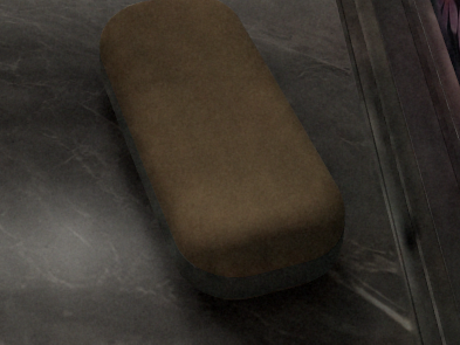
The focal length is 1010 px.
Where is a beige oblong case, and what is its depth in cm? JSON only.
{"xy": [232, 198], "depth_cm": 41.6}
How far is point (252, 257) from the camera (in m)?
0.407
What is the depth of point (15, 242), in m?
0.458
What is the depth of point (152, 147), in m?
0.447
